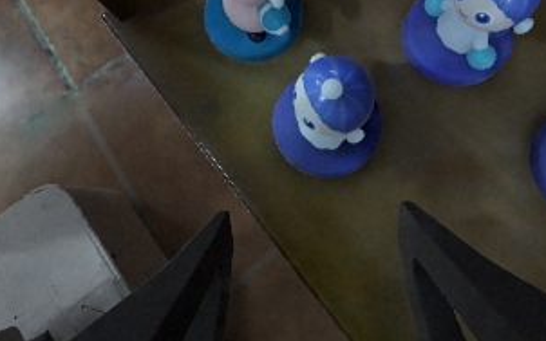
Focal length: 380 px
farther from camera (the lamb figurine near (268, 11) vs the spot at (261, 161)): The spot at (261, 161)
farther from camera (the spot at (149, 152) vs the blue hatted figurine near (313, 136)): The spot at (149, 152)
farther from camera (the spot at (528, 9) vs the spot at (517, 55)): The spot at (517, 55)
farther from camera (the spot at (507, 190) vs the spot at (149, 282)): The spot at (507, 190)
the spot at (384, 275) depth from viewpoint: 0.15 metres
line length the blue hatted figurine near (313, 136) to the lamb figurine near (268, 11): 0.05 metres
